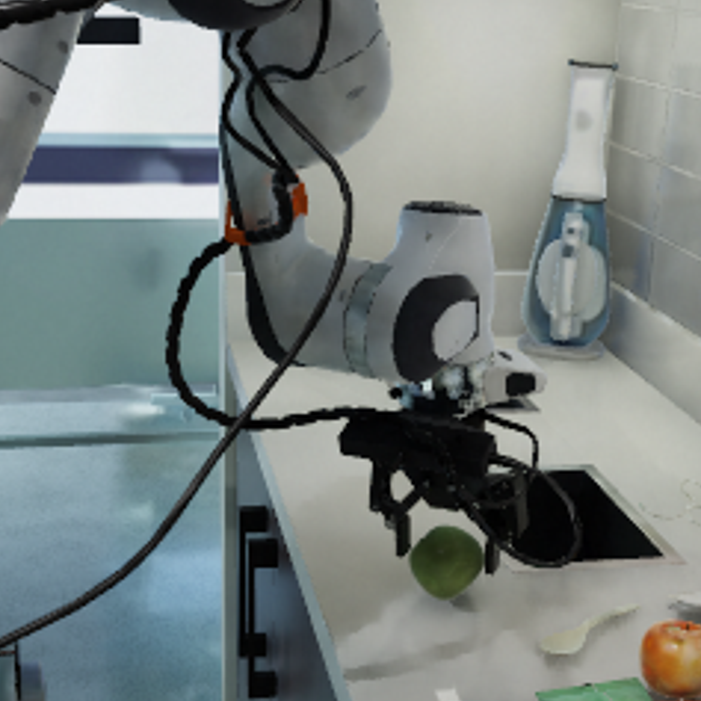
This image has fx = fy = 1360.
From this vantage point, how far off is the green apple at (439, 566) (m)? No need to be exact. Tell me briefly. Estimated at 1.2m.
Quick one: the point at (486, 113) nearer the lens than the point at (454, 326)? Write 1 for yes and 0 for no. 0
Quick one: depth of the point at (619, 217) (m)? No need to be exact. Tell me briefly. About 2.1m.
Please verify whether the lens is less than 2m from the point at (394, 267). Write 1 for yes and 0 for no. 1
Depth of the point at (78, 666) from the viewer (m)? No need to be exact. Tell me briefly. Its depth is about 2.8m.
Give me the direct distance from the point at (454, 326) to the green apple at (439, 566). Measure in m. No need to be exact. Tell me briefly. Approximately 0.3m.
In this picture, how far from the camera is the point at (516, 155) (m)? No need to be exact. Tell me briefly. It's about 2.1m away.
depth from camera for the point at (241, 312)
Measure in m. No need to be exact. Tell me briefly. Its depth is about 2.1m.
